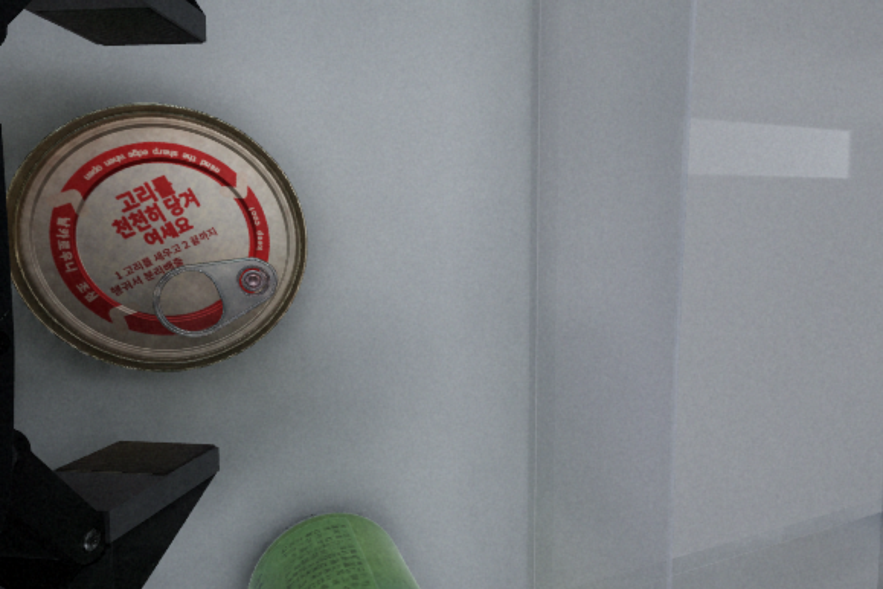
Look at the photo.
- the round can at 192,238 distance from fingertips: 1.3 centimeters.
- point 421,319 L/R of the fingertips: Right.
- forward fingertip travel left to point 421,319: 7.4 centimeters.
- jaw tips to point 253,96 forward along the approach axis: 4.3 centimeters.
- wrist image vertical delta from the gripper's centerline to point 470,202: 2.1 centimeters up.
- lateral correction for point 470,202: Right.
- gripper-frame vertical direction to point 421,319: Down.
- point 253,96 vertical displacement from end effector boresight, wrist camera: 5.3 centimeters up.
